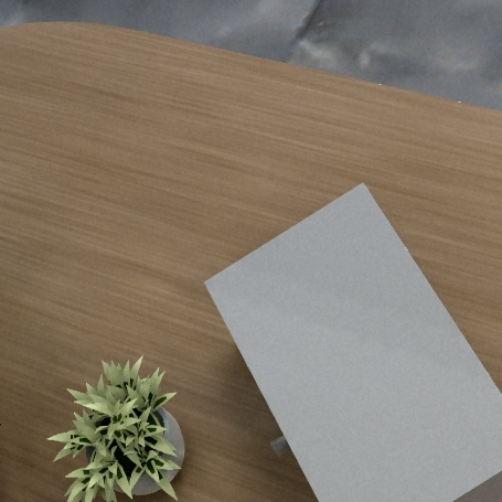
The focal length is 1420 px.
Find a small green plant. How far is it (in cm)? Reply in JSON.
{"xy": [137, 447], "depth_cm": 98.2}
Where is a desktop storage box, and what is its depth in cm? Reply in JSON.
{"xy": [345, 277], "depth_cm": 97.8}
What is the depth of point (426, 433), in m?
0.901
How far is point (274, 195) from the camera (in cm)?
113.6
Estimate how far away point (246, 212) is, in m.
1.137
